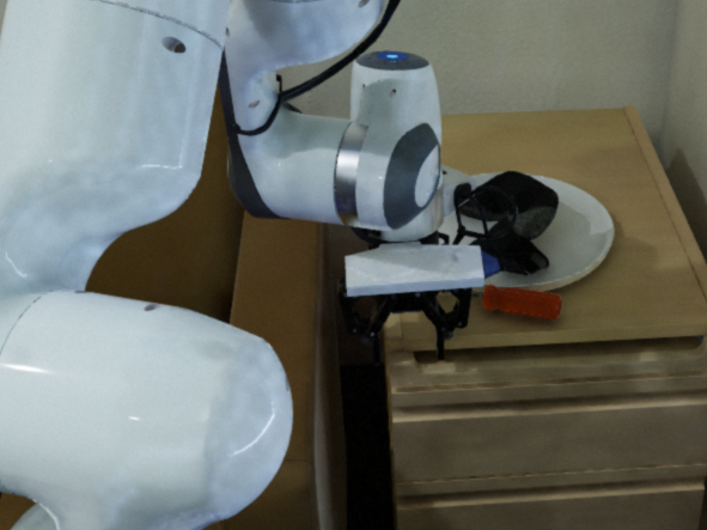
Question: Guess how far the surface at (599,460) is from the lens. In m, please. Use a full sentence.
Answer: Looking through the camera, the surface at (599,460) is about 1.41 m away.

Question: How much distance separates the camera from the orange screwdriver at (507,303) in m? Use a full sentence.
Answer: The distance from the camera to the orange screwdriver at (507,303) is 1.34 m.

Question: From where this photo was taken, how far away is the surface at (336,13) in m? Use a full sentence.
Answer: The distance between the lens and the surface at (336,13) is 0.86 m.

